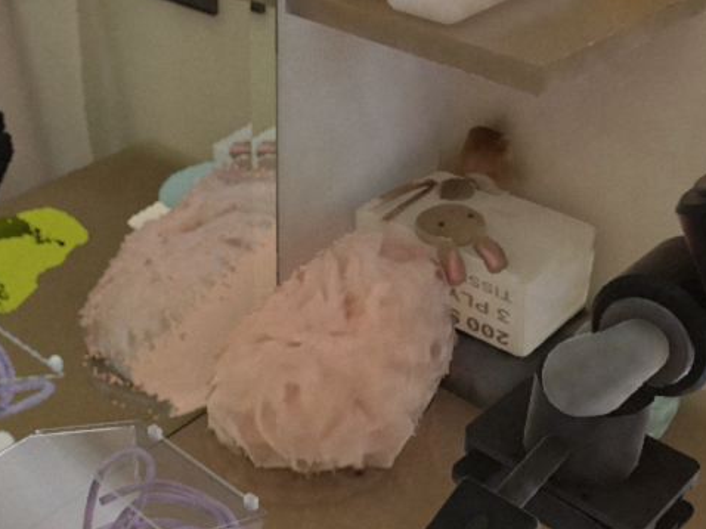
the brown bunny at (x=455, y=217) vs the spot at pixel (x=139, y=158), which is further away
It's the brown bunny at (x=455, y=217).
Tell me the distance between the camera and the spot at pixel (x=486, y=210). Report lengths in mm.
Roughly 825 mm from the viewpoint.
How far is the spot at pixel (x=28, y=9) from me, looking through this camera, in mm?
It's roughly 530 mm from the lens.
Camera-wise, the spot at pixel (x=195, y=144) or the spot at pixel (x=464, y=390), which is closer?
The spot at pixel (x=195, y=144), I think.
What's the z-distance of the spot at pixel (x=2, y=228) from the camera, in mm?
About 567 mm from the camera.
